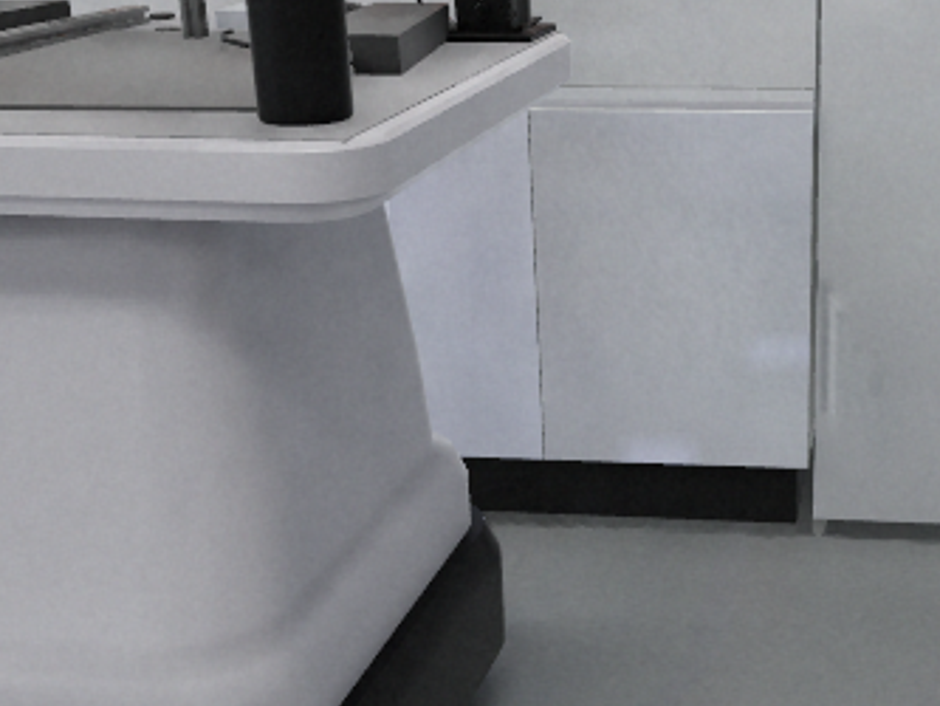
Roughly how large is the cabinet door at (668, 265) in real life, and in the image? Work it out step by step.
Physical size ≈ 49.2 cm
Opposite edges: (666, 462), (670, 110)
Size in the image = √((670 - 666)² + (462 - 110)²) = 352 px
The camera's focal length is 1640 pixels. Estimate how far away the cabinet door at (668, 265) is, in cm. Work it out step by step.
Distance from the camera = focal length × physical size / size in the image = 1640 × 49.2 / 352 = 229.2 cm
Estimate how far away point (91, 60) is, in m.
1.53
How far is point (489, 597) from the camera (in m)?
1.84
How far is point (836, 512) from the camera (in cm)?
231.8
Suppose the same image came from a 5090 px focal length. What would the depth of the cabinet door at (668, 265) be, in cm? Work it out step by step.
Distance from the camera = focal length × physical size / size in the image = 5090 × 49.2 / 352 = 711.4 cm
